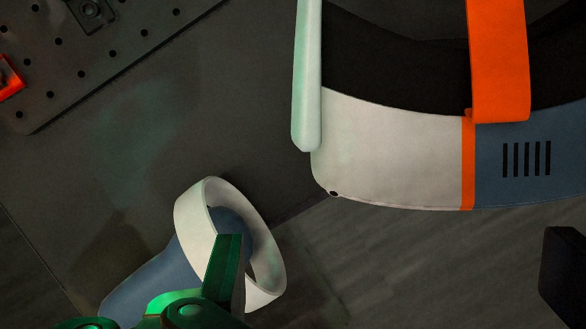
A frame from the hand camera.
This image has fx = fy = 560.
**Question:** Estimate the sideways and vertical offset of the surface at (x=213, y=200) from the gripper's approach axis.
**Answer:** left 3.0 inches / down 2.6 inches

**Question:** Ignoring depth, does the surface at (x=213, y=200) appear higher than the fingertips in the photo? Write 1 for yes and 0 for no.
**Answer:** 1

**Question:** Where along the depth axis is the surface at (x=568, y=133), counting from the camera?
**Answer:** 10.1 inches

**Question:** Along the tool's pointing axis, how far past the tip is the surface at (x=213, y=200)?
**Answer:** 8.4 inches

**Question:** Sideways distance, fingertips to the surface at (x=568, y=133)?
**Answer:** right 4.0 inches

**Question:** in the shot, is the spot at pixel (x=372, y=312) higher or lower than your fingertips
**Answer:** lower

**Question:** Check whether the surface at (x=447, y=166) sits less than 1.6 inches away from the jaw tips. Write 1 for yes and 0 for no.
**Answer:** 0

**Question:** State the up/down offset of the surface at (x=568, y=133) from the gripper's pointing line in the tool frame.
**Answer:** up 0.4 inches

